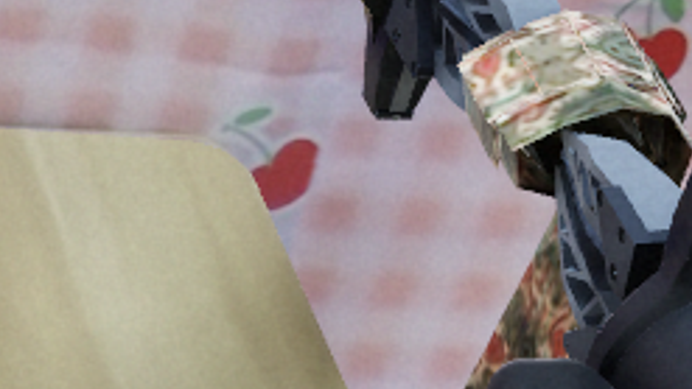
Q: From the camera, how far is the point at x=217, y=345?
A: 2.13 meters
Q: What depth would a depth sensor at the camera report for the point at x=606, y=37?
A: 1.60 meters
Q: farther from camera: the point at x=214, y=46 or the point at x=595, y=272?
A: the point at x=214, y=46
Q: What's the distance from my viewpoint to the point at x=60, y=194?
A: 2.19 meters
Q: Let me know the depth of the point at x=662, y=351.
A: 1.47 meters
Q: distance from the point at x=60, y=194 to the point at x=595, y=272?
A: 0.68 meters
